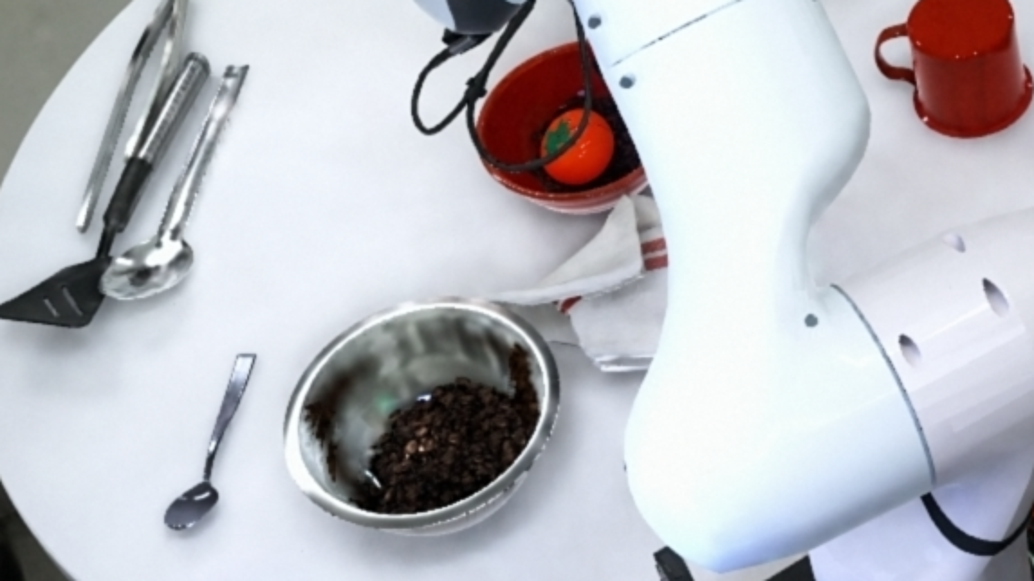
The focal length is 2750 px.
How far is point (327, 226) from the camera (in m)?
2.172
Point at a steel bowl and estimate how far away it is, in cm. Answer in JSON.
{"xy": [412, 358], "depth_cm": 201.3}
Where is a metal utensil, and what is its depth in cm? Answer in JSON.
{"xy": [147, 258], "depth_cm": 219.4}
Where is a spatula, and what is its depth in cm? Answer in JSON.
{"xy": [197, 65], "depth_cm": 229.3}
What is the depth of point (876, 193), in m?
2.055
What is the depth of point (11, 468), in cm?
209.4
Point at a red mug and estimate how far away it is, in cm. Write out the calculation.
Location: (950, 76)
Edges: (916, 2), (1015, 121)
Size in the image = sqrt((1015 - 916)**2 + (121 - 2)**2) = 155 px
True size ~ 11.7 cm
Distance = focal length * true size / size in the image = 2750 * 11.7 / 155 = 207.6 cm
